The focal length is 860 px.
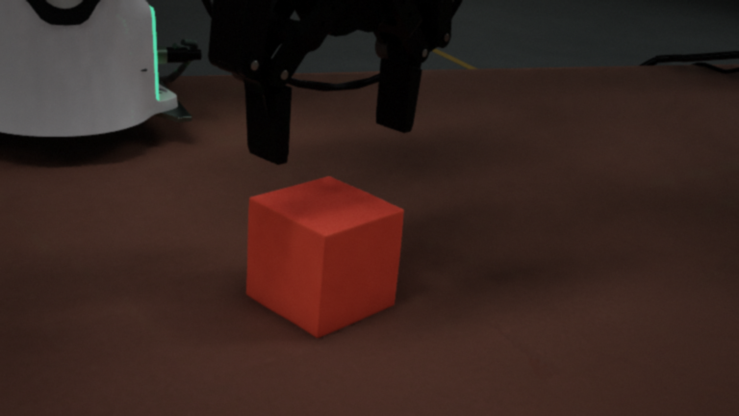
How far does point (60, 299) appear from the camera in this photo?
46.7 cm

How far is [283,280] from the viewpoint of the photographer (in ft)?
1.515

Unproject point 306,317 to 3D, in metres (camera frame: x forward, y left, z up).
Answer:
(0.455, 0.033, -0.058)

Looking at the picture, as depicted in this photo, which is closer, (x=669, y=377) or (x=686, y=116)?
(x=669, y=377)

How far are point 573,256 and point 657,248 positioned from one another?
0.231ft

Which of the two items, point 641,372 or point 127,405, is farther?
point 641,372

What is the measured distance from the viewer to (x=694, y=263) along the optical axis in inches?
23.15

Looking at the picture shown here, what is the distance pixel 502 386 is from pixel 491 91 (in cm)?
59.3

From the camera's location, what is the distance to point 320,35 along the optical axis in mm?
400

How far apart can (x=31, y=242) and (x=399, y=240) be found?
9.03 inches

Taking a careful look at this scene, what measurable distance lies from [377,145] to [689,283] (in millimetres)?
303

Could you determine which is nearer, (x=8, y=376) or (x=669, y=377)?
(x=8, y=376)

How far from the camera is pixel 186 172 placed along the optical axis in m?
0.657

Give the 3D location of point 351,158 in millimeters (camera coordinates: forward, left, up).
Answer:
(723, 15, 42)

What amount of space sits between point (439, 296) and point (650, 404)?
0.450 ft

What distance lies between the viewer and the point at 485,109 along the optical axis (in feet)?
2.966

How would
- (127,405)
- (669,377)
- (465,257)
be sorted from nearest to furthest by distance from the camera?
(127,405)
(669,377)
(465,257)

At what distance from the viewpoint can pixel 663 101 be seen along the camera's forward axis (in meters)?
1.007

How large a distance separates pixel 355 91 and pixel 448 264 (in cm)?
40.8

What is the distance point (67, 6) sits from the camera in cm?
60.5

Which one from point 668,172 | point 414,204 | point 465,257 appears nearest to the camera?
point 465,257

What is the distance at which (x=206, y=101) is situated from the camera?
0.837 meters

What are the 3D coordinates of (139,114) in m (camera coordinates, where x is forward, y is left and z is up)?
(0.671, 0.180, 0.073)
